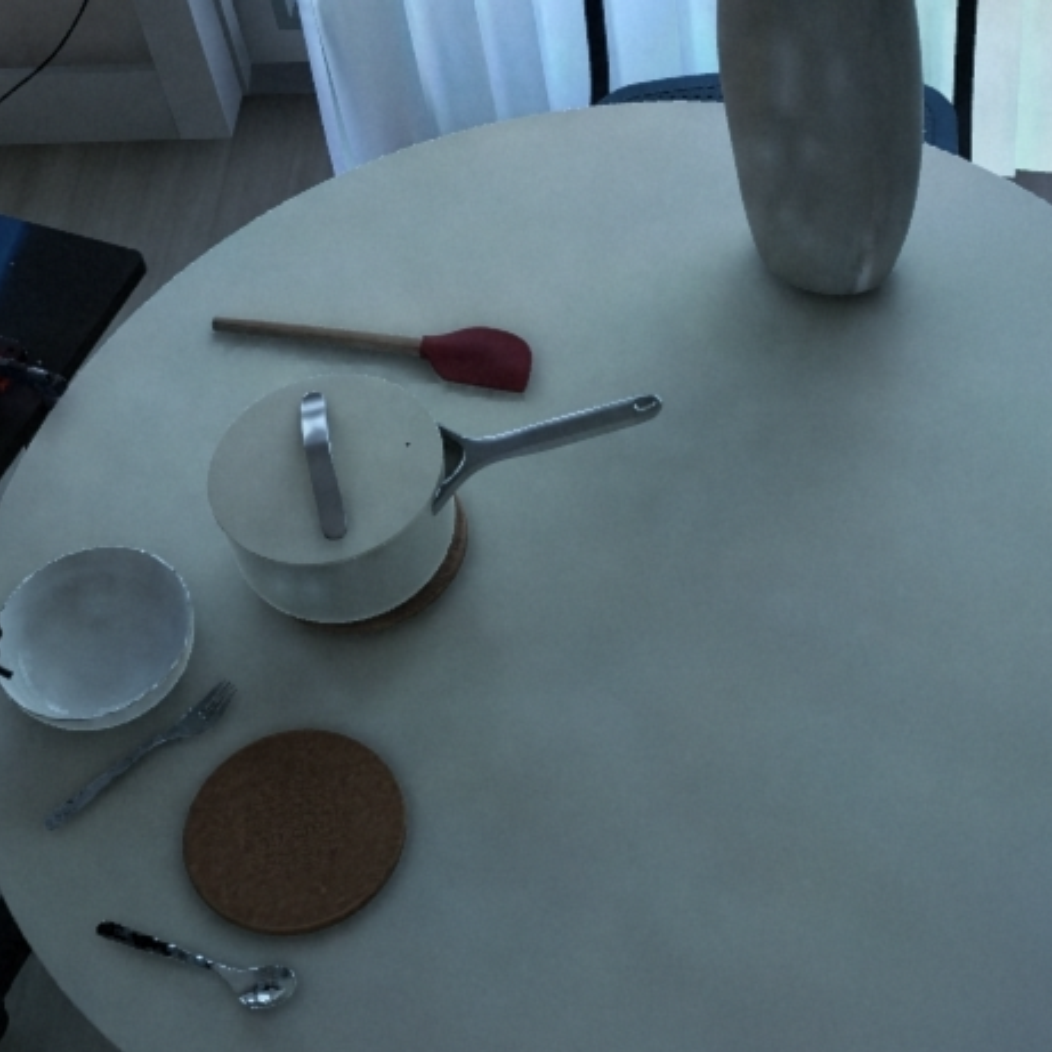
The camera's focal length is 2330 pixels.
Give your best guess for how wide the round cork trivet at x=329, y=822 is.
0.19 m
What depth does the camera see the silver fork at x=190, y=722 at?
1.97 m
